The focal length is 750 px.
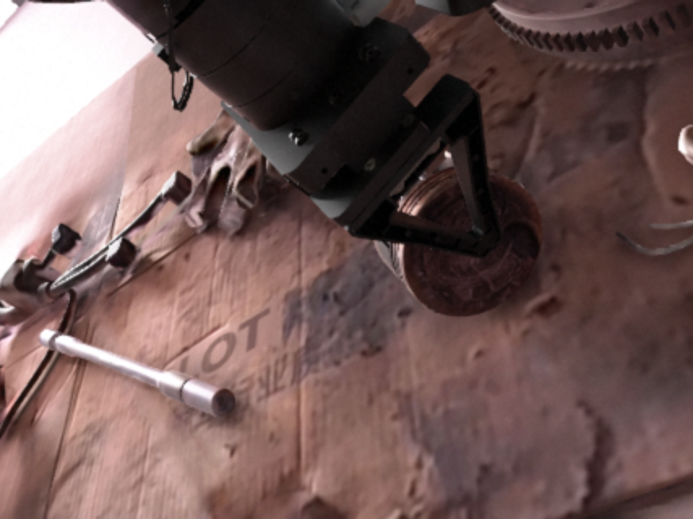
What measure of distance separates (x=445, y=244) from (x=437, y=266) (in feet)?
0.12

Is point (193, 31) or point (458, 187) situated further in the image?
point (458, 187)

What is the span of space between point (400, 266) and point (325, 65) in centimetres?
11.0

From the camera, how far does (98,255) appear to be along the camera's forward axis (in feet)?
2.27

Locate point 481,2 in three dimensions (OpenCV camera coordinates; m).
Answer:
(0.050, -0.095, 0.279)

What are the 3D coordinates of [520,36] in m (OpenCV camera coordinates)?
(0.099, -0.128, 0.431)

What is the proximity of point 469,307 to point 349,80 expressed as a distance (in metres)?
0.14

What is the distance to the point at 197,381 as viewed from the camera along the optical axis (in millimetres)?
485

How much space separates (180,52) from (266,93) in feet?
0.11

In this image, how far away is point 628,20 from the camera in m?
0.37

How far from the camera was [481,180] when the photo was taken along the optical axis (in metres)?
0.30

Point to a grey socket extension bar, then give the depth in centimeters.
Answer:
(224,403), 47.5 centimeters

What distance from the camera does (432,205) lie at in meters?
0.33

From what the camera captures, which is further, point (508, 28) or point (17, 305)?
point (17, 305)

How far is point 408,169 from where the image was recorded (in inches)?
10.37

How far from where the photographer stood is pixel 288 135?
0.27 m

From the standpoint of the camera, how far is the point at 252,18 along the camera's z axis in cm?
25.1
